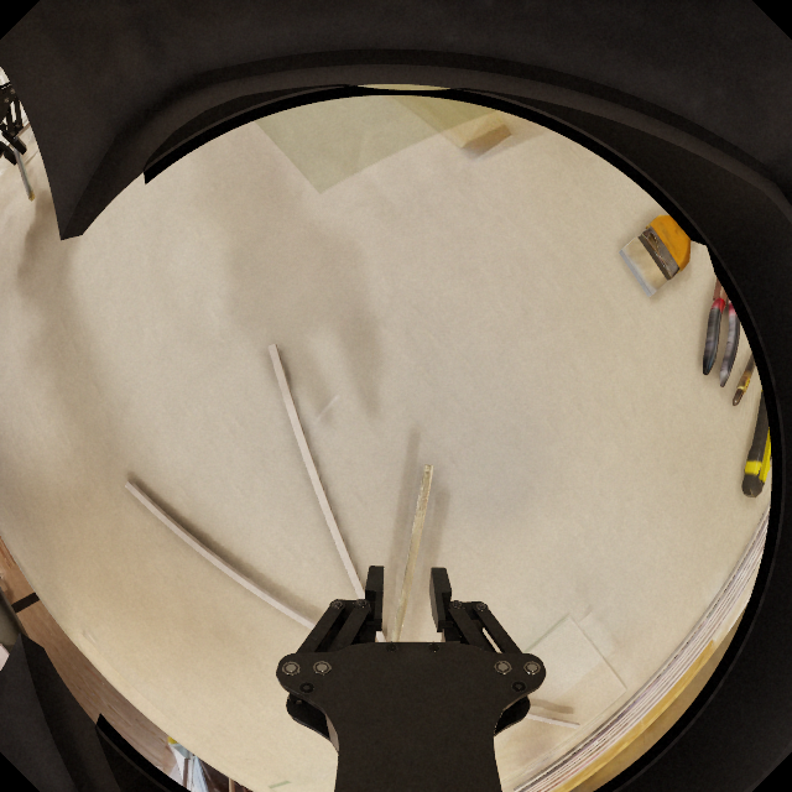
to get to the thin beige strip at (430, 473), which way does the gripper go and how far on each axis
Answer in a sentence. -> My fingers reach the thin beige strip at (430, 473) once I move 1.5 cm right, 3.5 cm up and 5.7 cm forward.
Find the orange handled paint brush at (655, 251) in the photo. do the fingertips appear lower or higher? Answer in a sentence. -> In the photo, the fingertips appear lower than the orange handled paint brush at (655, 251).
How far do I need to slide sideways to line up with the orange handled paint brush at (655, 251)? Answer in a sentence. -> The side-to-side move that centers the gripper on the orange handled paint brush at (655, 251) is 22.9 cm right.
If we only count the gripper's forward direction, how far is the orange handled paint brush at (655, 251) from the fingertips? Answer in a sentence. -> Depth-wise, along the approach, the orange handled paint brush at (655, 251) lies in front of the fingers by 13.0 cm.
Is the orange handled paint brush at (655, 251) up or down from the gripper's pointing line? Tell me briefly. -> You'd move up.
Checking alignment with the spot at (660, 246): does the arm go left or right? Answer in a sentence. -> To line up with the spot at (660, 246), the gripper must shift right.
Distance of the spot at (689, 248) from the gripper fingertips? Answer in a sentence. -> The straight-line distance between the gripper tips and the spot at (689, 248) is 39.1 cm.
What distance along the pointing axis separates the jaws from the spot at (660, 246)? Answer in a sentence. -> The forward offset of the spot at (660, 246) from the gripper's fingertips along the tool axis is 13.2 cm.
